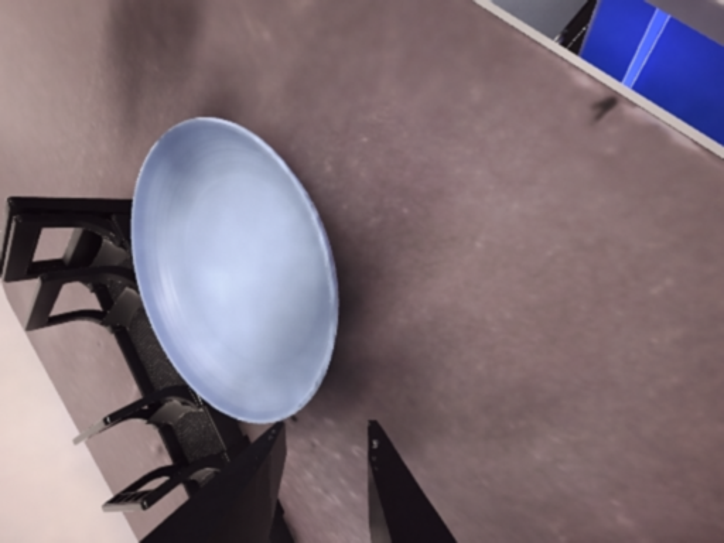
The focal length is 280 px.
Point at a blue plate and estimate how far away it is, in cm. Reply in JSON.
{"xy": [255, 344], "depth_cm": 21.6}
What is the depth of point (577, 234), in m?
0.11
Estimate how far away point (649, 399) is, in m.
0.11
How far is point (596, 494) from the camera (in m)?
0.13
